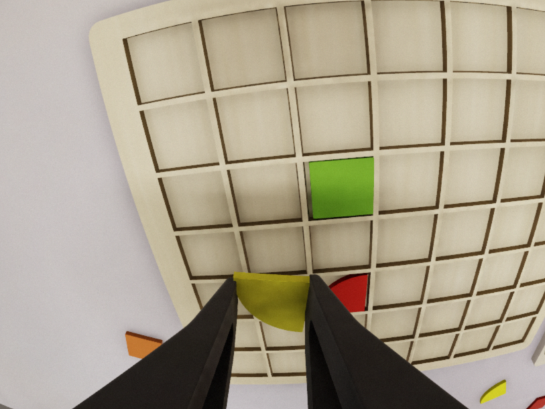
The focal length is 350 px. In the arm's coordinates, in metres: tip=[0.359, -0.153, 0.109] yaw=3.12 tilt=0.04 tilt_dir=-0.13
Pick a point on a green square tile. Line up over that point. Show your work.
Green square tile: at (353, 180)
Spot straight below the gripper: (276, 227)
Offset right in the picture ≈ 0.028 m
Offset up in the picture ≈ 0.026 m
Picture right, in the arm's axes = (cos(yaw), sin(yaw)) = (cos(3.12), sin(3.12)) = (-1.000, 0.022)
Picture up, in the arm's axes = (-sin(yaw), cos(yaw)) = (-0.022, -1.000)
Move = offset right * picture right + offset up * picture up = 0.028 * (-1.000, 0.022) + 0.026 * (-0.022, -1.000) = (-0.029, -0.025) m
Target = tip + move = (0.359, -0.153) + (-0.029, -0.025) = (0.330, -0.178) m
Length of the move = sqrt((-0.029)^2 + (-0.025)^2) = 0.038 m
Already lined up (within 0.02 m)? 0.038 >= 0.02, so no
